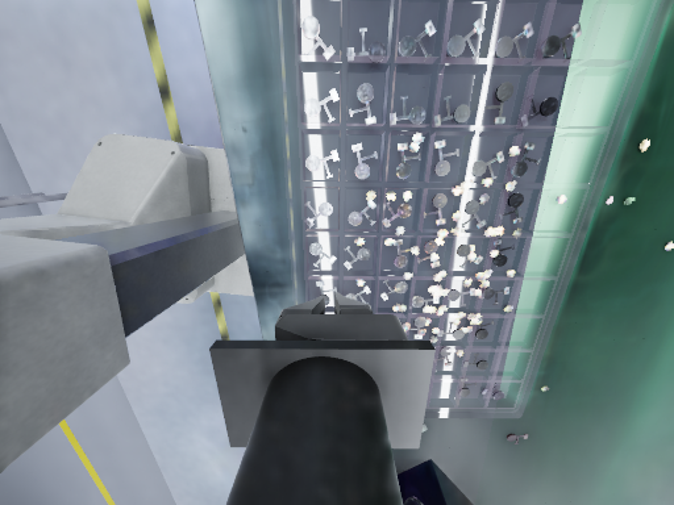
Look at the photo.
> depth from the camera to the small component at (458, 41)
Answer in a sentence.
From the viewpoint of this photo, the small component at (458, 41) is 149 mm away.
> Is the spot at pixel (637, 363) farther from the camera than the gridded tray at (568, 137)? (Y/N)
Y
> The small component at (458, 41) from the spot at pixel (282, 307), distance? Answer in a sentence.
Measured in 3D, the distance from the small component at (458, 41) to the spot at pixel (282, 307) is 264 mm.
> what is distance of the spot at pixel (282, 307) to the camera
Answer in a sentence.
The spot at pixel (282, 307) lies at roughly 219 mm from the camera.
